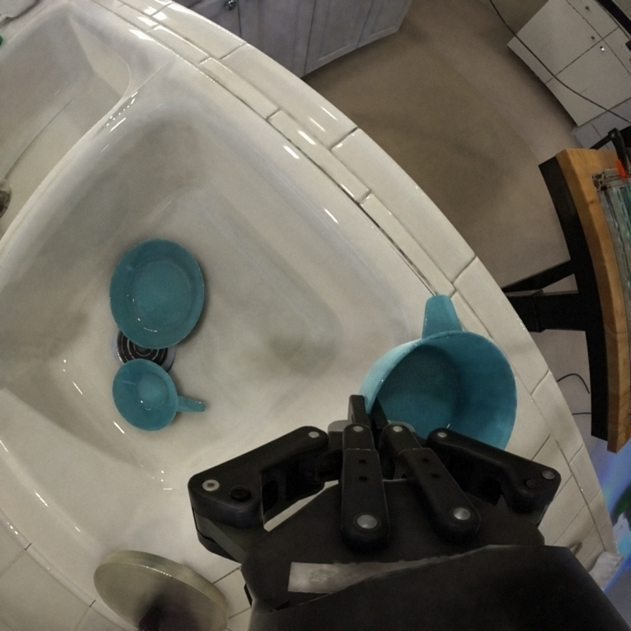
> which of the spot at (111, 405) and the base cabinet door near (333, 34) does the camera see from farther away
the base cabinet door near (333, 34)
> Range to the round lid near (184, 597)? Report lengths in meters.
0.197 m
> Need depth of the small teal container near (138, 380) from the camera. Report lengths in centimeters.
38.9 cm
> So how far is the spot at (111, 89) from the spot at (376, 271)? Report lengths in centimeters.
55.0 cm
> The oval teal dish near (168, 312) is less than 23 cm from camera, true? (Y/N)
N
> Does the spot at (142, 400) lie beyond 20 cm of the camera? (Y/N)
Y
